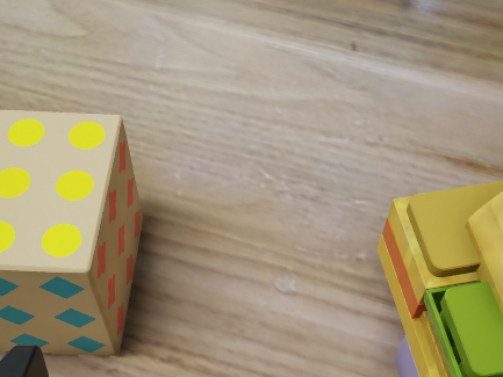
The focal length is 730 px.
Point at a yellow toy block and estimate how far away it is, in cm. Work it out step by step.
Location: (418, 230)
Edge pixels: (453, 187), (473, 281)
Size in the image = √((473 − 453)² + (281 − 187)²) = 96 px
Real size ≈ 3.0 cm
Distance = focal length × real size / size in the image = 730 × 3.0 / 96 = 22.8 cm
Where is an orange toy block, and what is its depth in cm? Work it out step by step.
Location: (387, 233)
Edge pixels: (385, 221), (420, 316)
Size in the image = √((420 − 385)² + (316 − 221)²) = 101 px
Real size ≈ 3.3 cm
Distance = focal length × real size / size in the image = 730 × 3.3 / 101 = 23.9 cm
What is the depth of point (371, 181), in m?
0.286
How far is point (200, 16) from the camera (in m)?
0.333
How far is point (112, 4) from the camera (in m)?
0.336
